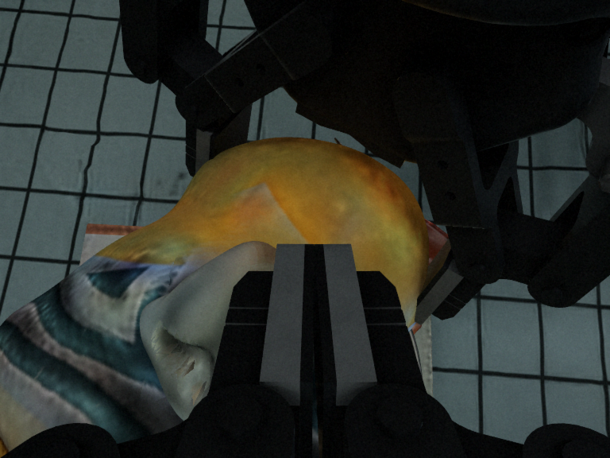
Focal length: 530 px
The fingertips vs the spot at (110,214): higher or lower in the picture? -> In the picture, the fingertips appear lower than the spot at (110,214).
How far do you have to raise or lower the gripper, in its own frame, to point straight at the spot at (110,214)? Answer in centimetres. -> Go 10.2 centimetres down.
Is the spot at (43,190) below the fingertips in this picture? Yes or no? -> No.
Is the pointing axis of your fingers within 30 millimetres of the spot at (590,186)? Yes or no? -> No
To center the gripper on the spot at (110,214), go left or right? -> I'm going with left.
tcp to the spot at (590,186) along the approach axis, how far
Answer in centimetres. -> That'd be 3.9 centimetres.
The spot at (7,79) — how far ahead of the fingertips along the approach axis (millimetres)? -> 309 millimetres.
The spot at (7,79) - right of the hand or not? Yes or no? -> No
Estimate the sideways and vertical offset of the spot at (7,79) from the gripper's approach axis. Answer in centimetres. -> It's 21.6 centimetres left and 3.0 centimetres down in the gripper's frame.
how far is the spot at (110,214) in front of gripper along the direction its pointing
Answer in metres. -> The spot at (110,214) is 0.237 metres ahead.
